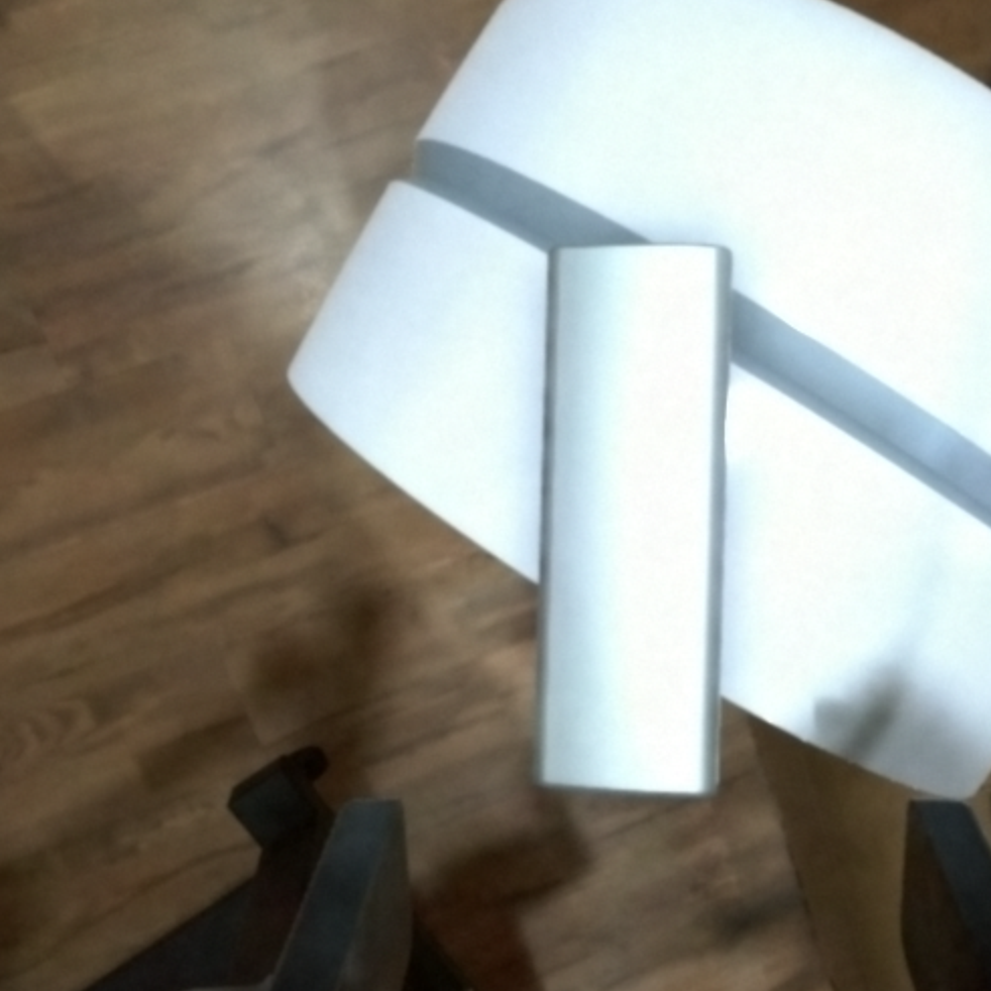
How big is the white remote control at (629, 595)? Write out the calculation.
True size ≈ 9.1 cm
Edges: (624, 795), (640, 242)
Size in the image = √((640 - 624)² + (795 - 242)²) = 553 px
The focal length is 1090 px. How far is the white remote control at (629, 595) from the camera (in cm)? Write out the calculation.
Depth = focal length · true size / size in the image = 1090 · 9.1 / 553 = 17.9 cm
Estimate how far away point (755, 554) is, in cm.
18.9
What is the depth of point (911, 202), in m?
0.183
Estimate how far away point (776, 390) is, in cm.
18.6
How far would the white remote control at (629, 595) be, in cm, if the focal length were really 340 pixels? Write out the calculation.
Depth = focal length · true size / size in the image = 340 · 9.1 / 553 = 5.6 cm
